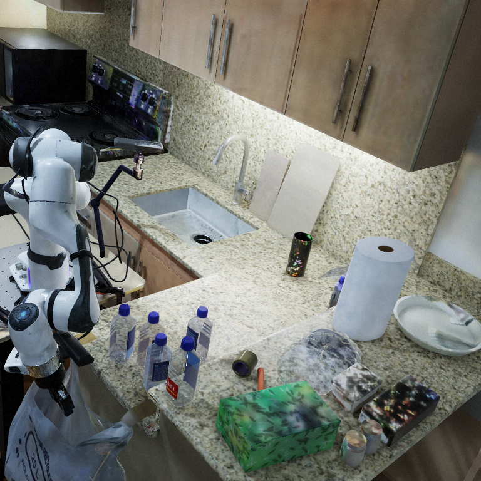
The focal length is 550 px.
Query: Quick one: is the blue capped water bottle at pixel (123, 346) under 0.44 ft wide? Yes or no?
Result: yes
